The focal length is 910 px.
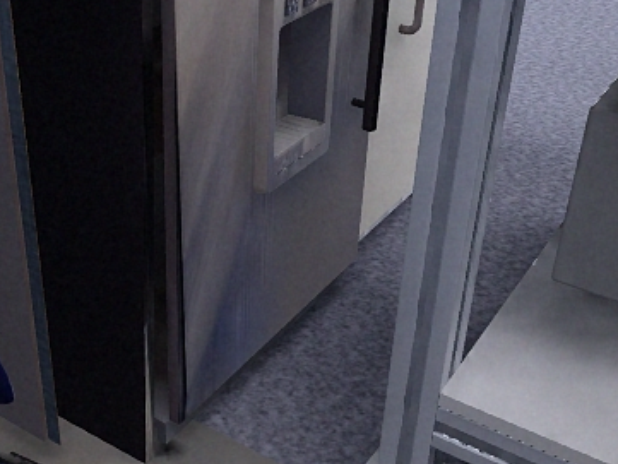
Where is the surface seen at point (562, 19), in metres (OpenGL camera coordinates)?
(0.523, 0.439, -1.899)

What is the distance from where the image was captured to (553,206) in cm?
122.2

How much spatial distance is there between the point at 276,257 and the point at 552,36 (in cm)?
115.1

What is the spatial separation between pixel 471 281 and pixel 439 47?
0.166 m

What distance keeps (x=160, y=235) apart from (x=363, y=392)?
12.68 inches

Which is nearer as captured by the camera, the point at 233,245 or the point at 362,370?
the point at 233,245

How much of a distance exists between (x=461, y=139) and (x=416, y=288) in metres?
0.111

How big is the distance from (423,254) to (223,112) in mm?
211

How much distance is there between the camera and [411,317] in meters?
0.601

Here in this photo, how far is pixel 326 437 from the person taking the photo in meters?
0.833

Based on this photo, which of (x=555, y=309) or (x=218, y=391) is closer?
(x=555, y=309)

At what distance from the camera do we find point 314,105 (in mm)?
827

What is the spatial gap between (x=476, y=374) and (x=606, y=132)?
0.196m

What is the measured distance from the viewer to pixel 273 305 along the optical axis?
882mm

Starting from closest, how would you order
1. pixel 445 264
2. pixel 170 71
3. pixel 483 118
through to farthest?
1. pixel 483 118
2. pixel 445 264
3. pixel 170 71

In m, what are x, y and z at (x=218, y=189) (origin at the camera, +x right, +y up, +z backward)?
(-0.073, 0.034, -0.724)

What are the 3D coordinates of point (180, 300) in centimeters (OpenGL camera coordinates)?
(-10.3, -5.5, -72.8)

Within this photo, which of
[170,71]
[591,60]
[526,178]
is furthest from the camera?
[591,60]

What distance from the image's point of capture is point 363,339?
3.139 ft

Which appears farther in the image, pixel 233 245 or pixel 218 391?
pixel 218 391

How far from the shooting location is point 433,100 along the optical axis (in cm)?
52.3

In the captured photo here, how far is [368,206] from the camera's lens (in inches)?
42.19

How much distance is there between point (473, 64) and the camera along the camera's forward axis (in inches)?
19.71
